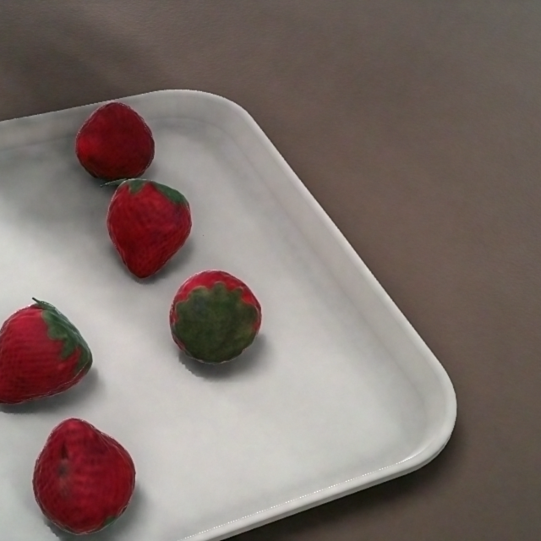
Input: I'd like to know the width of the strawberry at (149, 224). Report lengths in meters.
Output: 0.032m
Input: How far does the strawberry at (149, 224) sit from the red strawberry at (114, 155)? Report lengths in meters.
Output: 0.052m
